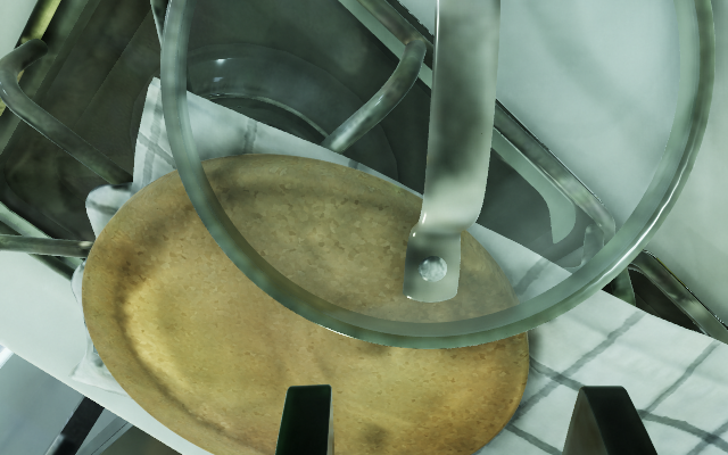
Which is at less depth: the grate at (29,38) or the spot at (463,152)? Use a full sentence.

Between the grate at (29,38) and the spot at (463,152), the one closer to the camera is the spot at (463,152).

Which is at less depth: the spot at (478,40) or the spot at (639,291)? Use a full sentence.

Between the spot at (478,40) and the spot at (639,291), the one closer to the camera is the spot at (478,40).

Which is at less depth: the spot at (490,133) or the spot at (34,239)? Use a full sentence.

Between the spot at (490,133) and the spot at (34,239), the one closer to the camera is the spot at (490,133).

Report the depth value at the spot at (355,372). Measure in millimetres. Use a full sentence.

In camera coordinates, the spot at (355,372) has a depth of 246 millimetres.

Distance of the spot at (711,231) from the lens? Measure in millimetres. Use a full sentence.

Relative to the camera, the spot at (711,231) sits at a depth of 238 millimetres.

